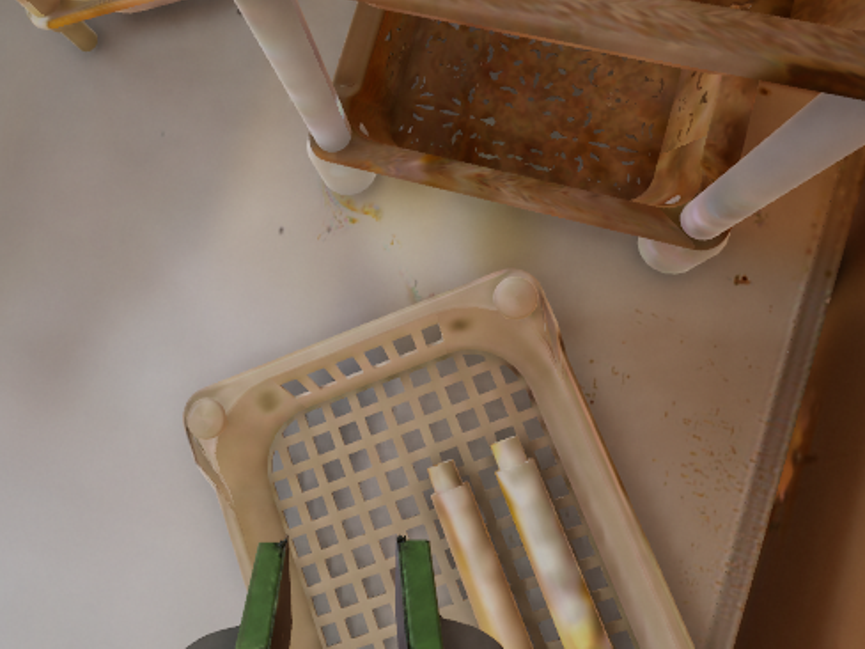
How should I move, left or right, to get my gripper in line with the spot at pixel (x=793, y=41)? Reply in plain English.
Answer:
Pretty sure it's right.
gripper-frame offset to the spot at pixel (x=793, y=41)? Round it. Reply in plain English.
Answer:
In the tool frame, the offset from the fingertips to the spot at pixel (x=793, y=41) is 10 cm to the right, 12 cm up and 1 cm forward.
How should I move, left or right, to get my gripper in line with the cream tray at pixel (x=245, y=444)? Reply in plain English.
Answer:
Pretty sure it's left.
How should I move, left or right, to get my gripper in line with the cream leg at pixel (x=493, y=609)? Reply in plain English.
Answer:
Pretty sure it's right.
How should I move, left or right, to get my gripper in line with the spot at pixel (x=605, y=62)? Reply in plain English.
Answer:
Pretty sure it's right.
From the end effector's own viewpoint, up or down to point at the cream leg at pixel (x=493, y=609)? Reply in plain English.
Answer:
Move down in the image.
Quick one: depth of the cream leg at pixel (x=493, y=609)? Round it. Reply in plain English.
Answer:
About 29 cm.
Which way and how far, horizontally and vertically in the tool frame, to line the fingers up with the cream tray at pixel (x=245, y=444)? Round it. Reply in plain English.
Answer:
Move 5 cm to the left and 4 cm down.
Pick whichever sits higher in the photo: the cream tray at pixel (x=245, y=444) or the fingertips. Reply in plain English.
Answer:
The cream tray at pixel (x=245, y=444) is higher in the photo.
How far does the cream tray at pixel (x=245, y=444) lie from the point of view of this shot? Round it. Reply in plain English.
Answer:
Roughly 32 cm.
